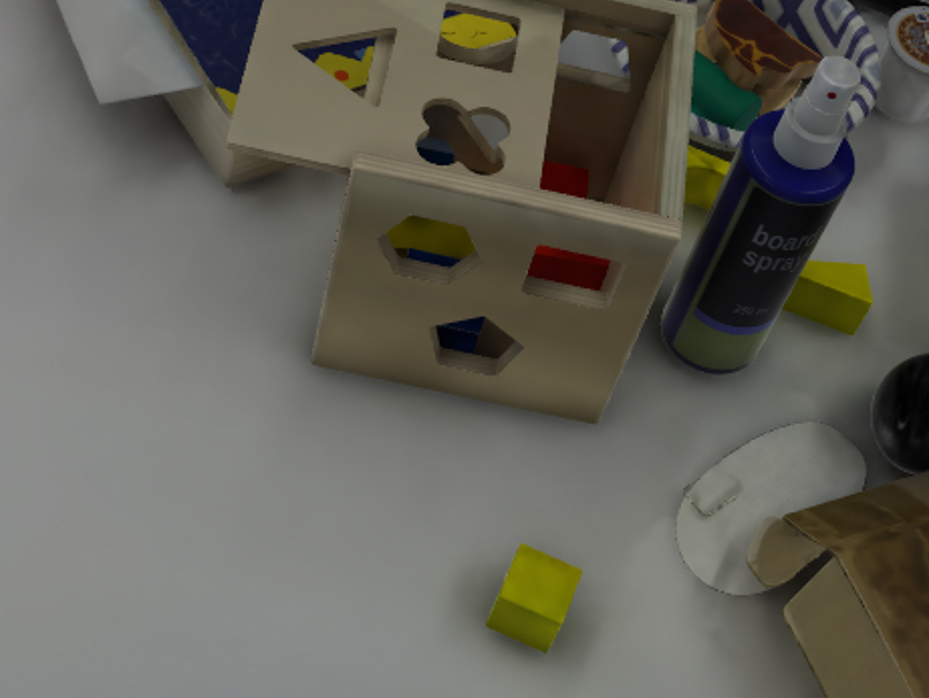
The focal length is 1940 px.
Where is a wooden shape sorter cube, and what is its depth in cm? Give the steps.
Location: (547, 323)
Endpoints: (355, 153), (682, 222)
Size in pixels = √((682 - 355)² + (222 - 153)²) = 334 px
Physical size ≈ 13.9 cm
Depth = focal length · physical size / size in pixels = 1940 · 13.9 / 334 = 80.7 cm
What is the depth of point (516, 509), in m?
0.890
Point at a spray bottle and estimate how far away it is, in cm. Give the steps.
Location: (750, 235)
Endpoints: (703, 222), (803, 269)
Size in pixels = √((803 - 703)² + (269 - 222)²) = 110 px
Physical size ≈ 5.0 cm
Depth = focal length · physical size / size in pixels = 1940 · 5.0 / 110 = 88.2 cm
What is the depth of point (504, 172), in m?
0.824
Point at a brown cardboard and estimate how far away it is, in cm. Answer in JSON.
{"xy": [923, 608], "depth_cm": 83.5}
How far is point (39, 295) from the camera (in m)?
0.908
